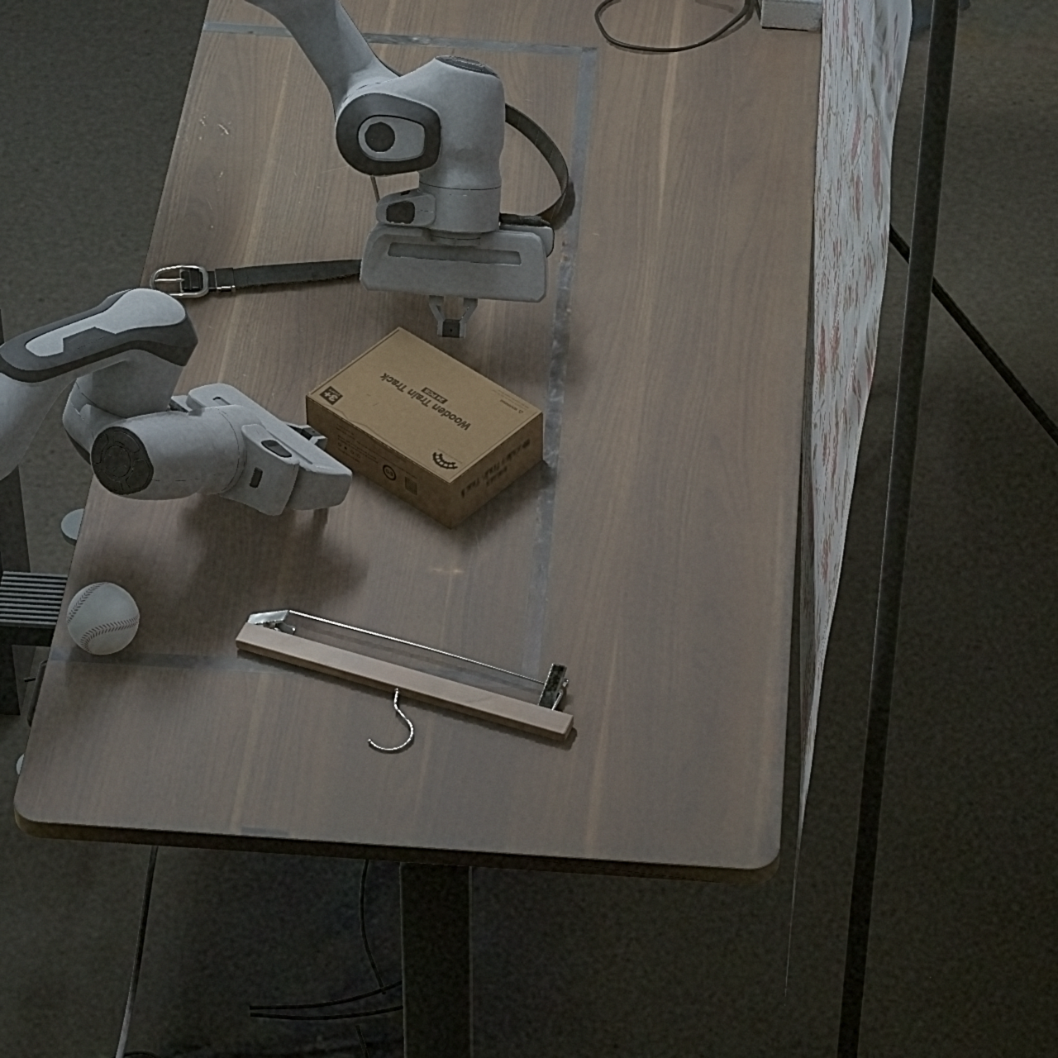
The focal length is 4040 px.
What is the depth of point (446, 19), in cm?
482.0
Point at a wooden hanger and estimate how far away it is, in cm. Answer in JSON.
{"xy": [398, 679], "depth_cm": 401.6}
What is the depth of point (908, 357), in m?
3.635
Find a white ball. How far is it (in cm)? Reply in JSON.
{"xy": [110, 615], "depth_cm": 401.0}
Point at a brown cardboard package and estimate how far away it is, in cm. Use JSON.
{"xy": [487, 444], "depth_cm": 418.6}
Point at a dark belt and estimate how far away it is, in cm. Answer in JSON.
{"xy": [240, 278], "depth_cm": 446.2}
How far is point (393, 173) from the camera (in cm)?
425.5
